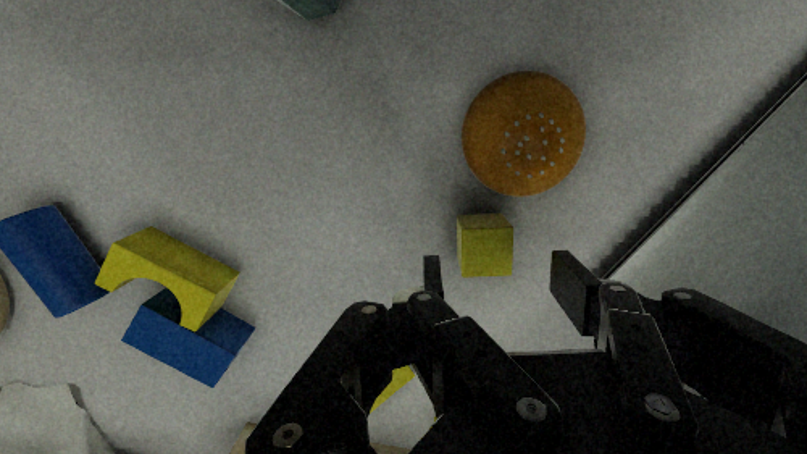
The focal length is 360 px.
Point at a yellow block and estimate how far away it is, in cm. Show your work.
Position in the image: (488, 244)
Endpoints: (485, 213), (485, 275)
Size in the image = 275 - 213 = 62 px
Actual size ≈ 3.8 cm
Distance = focal length × actual size / size in the image = 360 × 3.8 / 62 = 22.1 cm
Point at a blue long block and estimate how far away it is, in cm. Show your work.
Position in the image: (213, 344)
Endpoints: (138, 307), (235, 358)
Size in the image = √((235 - 138)² + (358 - 307)²) = 110 px
Actual size ≈ 6.1 cm
Distance = focal length × actual size / size in the image = 360 × 6.1 / 110 = 20.0 cm
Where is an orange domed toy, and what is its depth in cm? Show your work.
Position in the image: (526, 117)
Endpoints: (523, 69), (523, 197)
Size in the image = 197 - 69 = 128 px
Actual size ≈ 7.1 cm
Distance = focal length × actual size / size in the image = 360 × 7.1 / 128 = 20.0 cm
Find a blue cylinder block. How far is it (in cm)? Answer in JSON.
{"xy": [18, 236], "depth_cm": 19.5}
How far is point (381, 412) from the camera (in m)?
0.27
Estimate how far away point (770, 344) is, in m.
0.09
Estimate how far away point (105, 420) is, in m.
0.27
